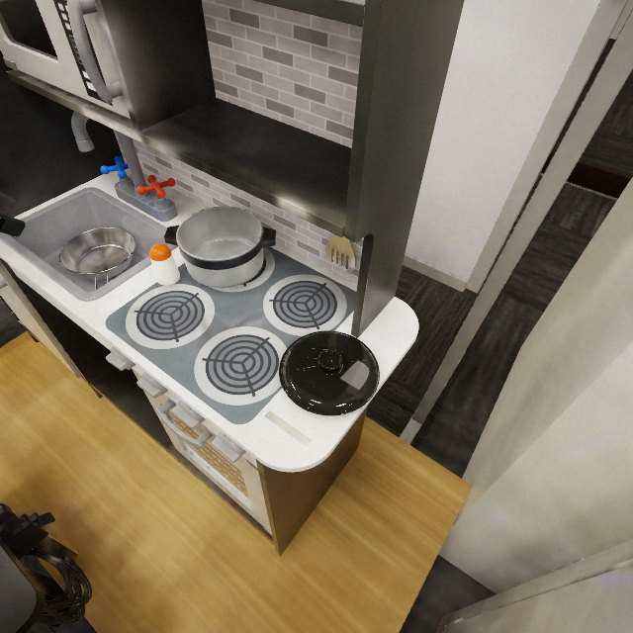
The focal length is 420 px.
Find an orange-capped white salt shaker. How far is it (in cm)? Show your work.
Position in the image: (162, 264)
Endpoints: (155, 244), (171, 284)
Size in the image = sqrt((171 - 155)^2 + (284 - 244)^2) = 43 px
Real size: about 6.2 cm
Depth = focal length * real size / size in the image = 420 * 6.2 / 43 = 60.6 cm
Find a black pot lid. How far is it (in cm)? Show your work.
Position in the image: (325, 360)
Endpoints: (278, 373), (379, 373)
Size in the image = 379 - 278 = 101 px
Real size: about 12.2 cm
Depth = focal length * real size / size in the image = 420 * 12.2 / 101 = 50.7 cm
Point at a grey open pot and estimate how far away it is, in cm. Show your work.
Position in the image: (207, 242)
Endpoints: (187, 269), (257, 217)
Size in the image = sqrt((257 - 187)^2 + (269 - 217)^2) = 87 px
Real size: about 12.8 cm
Depth = focal length * real size / size in the image = 420 * 12.8 / 87 = 61.8 cm
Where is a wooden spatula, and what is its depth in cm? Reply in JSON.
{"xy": [342, 245], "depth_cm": 58.4}
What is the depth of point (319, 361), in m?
0.499
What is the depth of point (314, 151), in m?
0.481
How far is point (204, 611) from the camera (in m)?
0.797
